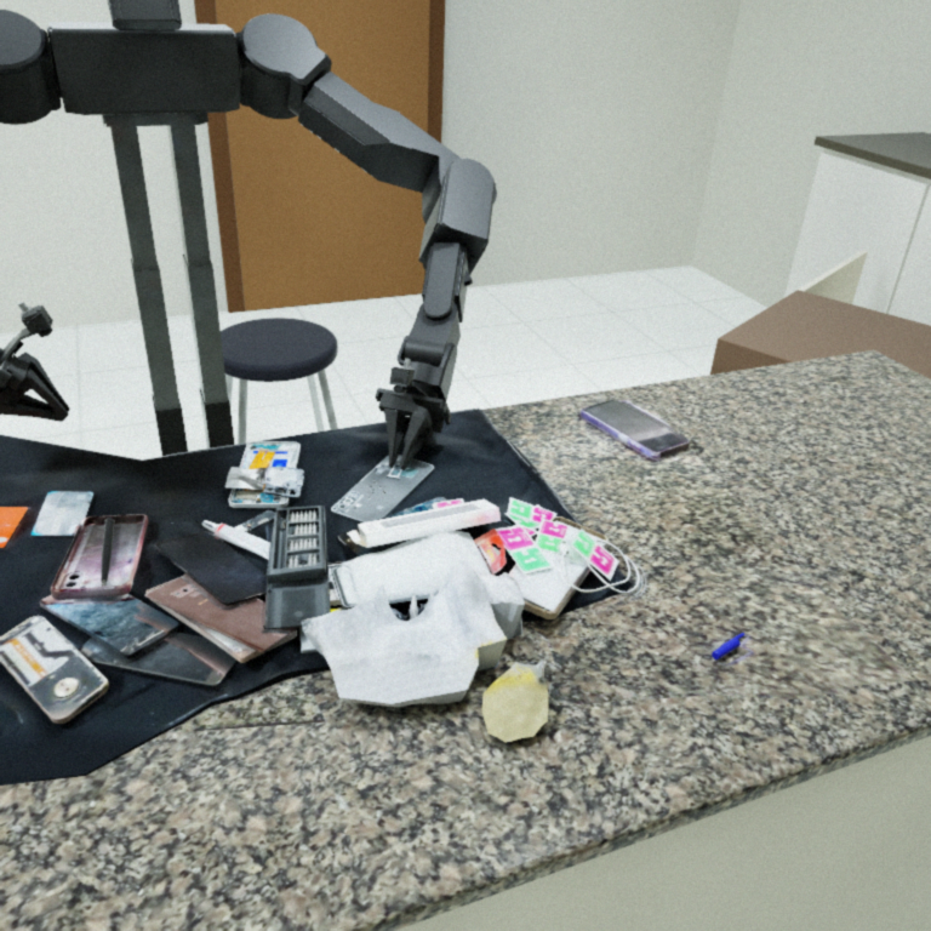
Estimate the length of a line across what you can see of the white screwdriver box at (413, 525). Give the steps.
True span ≈ 18.1 cm
Edge pixels: (351, 538), (499, 508)
Span in the image = sqrt((499 - 351)^2 + (538 - 508)^2) = 151 px
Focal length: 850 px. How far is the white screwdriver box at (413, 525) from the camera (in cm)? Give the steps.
Distance from the camera = focal length * true span / span in the image = 850 * 18.1 / 151 = 101.9 cm
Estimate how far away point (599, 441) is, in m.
1.31
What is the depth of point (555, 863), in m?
0.71
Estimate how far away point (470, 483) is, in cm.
118.5
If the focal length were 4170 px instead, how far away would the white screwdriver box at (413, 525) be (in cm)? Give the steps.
Distance from the camera = focal length * true span / span in the image = 4170 * 18.1 / 151 = 499.8 cm
